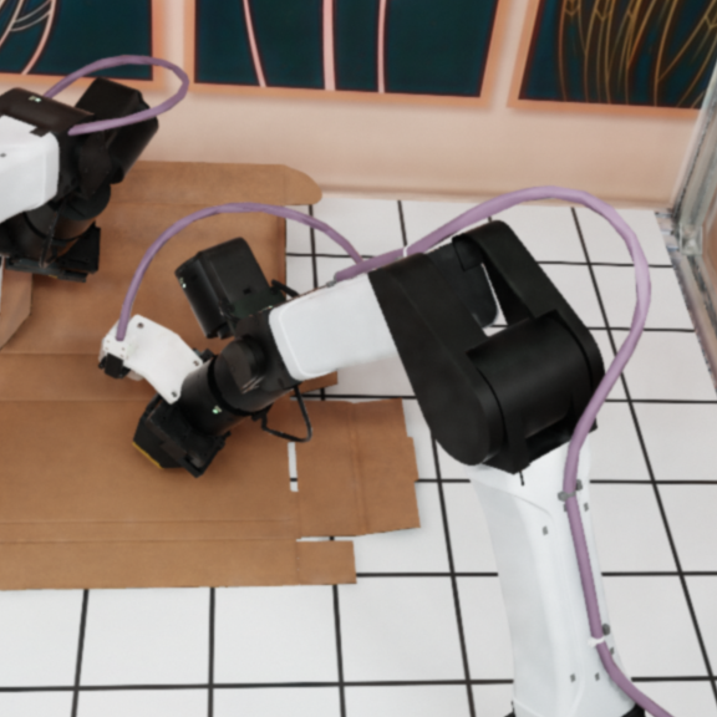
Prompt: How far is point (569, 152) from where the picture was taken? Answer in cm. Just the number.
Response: 144

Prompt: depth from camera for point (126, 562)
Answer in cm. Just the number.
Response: 105

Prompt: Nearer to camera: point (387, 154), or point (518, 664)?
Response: point (518, 664)

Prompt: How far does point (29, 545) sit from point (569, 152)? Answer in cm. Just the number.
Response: 75

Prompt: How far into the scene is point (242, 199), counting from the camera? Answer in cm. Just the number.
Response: 127

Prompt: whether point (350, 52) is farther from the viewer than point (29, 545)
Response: Yes.

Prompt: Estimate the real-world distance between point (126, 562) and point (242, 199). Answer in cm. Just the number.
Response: 40

